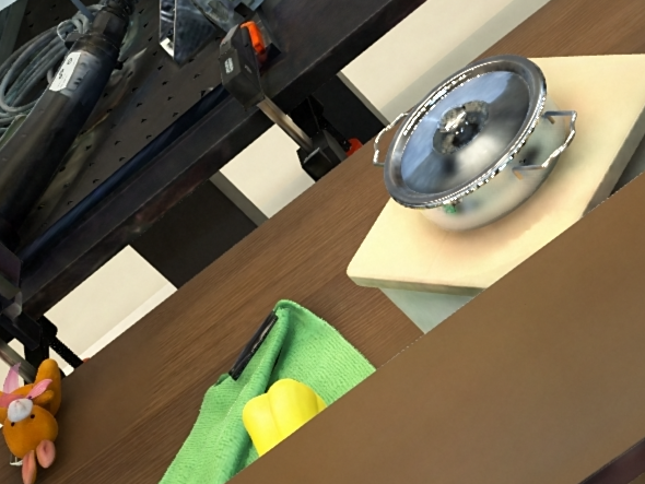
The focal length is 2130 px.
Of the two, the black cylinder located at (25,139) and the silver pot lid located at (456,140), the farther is the black cylinder.
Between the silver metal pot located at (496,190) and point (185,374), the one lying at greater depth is point (185,374).
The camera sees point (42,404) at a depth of 1.43 metres.
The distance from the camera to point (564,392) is 0.93 metres.
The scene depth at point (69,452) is 1.42 metres.
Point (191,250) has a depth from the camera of 1.61 metres.
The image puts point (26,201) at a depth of 1.53 metres.
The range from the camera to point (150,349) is 1.43 metres.
